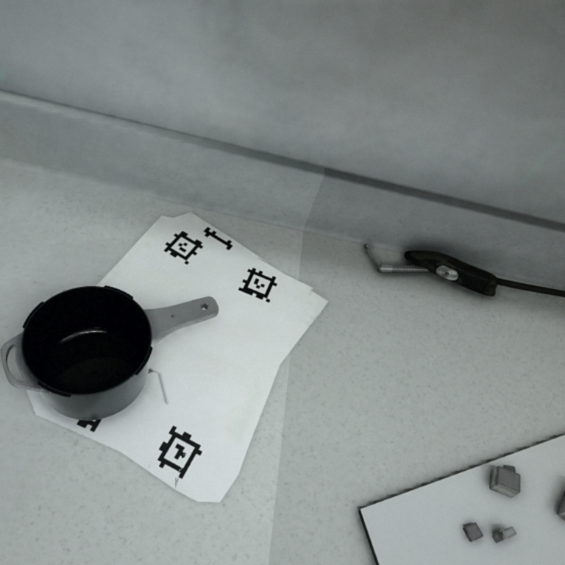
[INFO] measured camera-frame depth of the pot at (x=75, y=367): 55.6 cm
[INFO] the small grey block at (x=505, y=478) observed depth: 56.8 cm
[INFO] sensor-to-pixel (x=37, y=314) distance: 50.5 cm
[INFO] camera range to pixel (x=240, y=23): 52.4 cm
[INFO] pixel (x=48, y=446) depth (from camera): 51.4 cm
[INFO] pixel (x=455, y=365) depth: 66.3 cm
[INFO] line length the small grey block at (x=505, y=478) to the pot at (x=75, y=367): 46.2 cm
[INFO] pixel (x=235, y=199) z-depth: 70.3 cm
